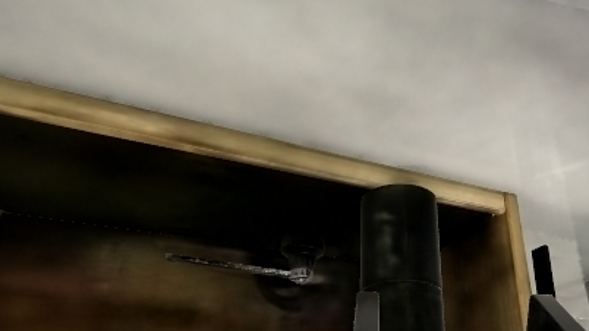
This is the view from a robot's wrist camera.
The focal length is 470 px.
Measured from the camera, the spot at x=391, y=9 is 143 mm away.
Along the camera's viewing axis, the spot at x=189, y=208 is 252 mm out.
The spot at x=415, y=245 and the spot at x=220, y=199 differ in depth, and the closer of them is the spot at x=415, y=245.
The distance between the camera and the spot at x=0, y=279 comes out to 259 mm.
